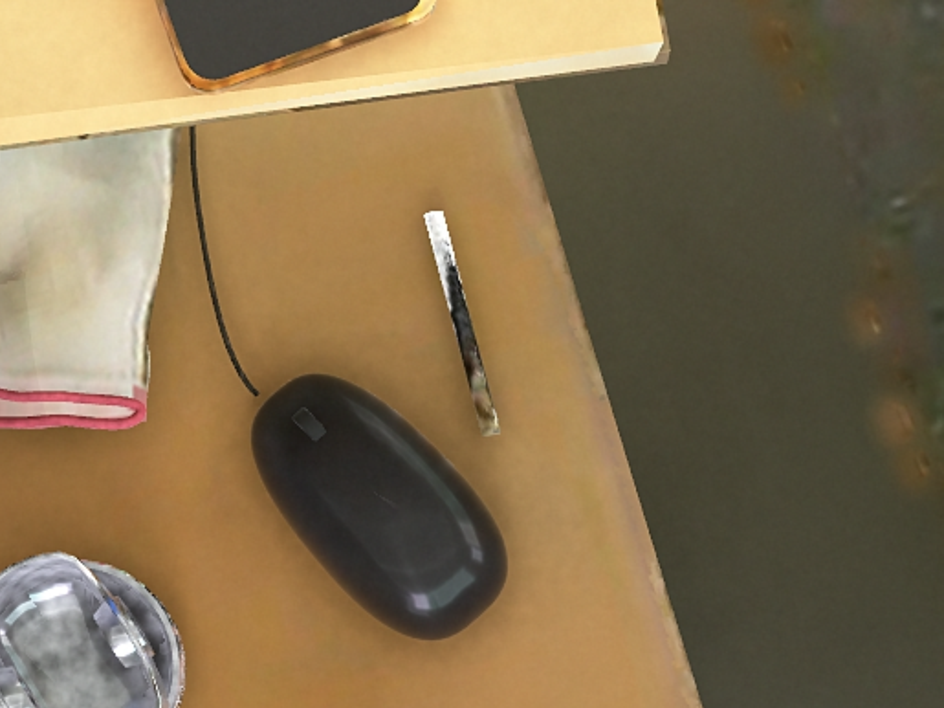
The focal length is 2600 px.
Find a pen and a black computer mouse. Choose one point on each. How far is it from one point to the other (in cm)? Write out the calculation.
Pen: pixel (439, 233), depth ≈ 96.5 cm
Black computer mouse: pixel (426, 575), depth ≈ 91.3 cm
Gap in the image plane ≈ 12.4 cm
Depth gap = 96.5 − 91.3 = 5.2 cm
Total distance = √(gap in the image plane² + depth gap²) = √(12.4² + 5.2²) = 13.4 cm
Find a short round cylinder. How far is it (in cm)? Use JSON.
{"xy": [61, 672], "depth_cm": 94.0}
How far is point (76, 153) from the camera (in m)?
0.956
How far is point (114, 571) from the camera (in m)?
0.937
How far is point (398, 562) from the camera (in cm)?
91.3
